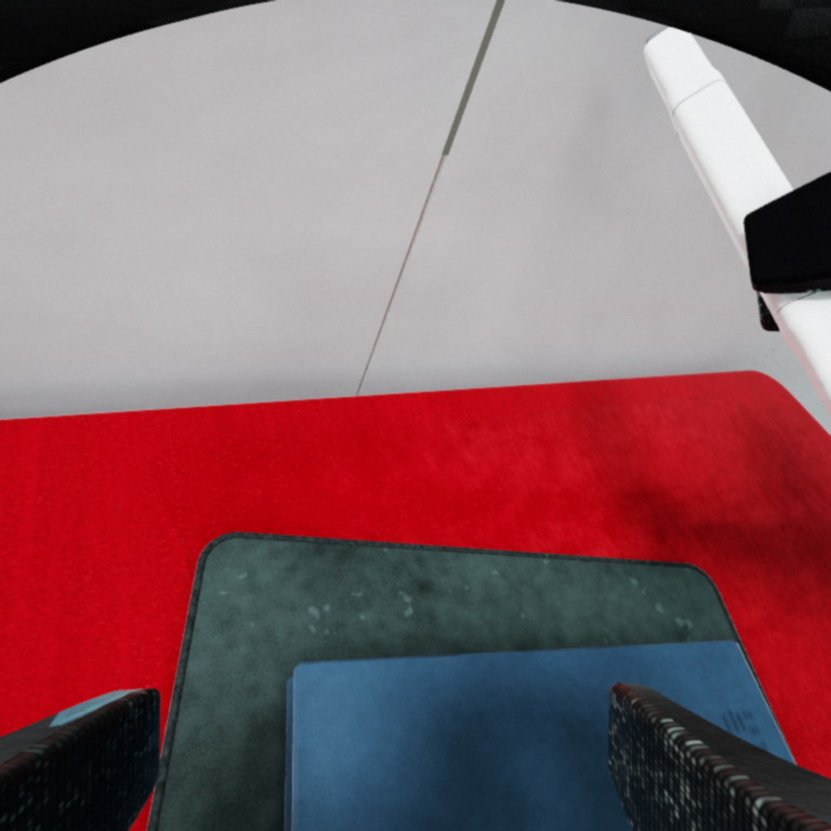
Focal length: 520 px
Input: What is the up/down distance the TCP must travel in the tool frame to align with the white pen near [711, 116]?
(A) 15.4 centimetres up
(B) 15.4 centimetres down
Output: (A)
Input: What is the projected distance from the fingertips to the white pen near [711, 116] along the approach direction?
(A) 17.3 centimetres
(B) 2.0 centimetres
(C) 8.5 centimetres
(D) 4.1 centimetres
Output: (D)
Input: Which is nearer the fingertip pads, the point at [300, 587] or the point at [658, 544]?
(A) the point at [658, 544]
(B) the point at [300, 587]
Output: (B)
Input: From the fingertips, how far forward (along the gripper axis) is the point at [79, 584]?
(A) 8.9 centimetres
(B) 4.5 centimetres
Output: (A)
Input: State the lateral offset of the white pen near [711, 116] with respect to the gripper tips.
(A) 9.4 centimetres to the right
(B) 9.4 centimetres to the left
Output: (A)
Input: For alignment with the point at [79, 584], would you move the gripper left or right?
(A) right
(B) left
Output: (B)
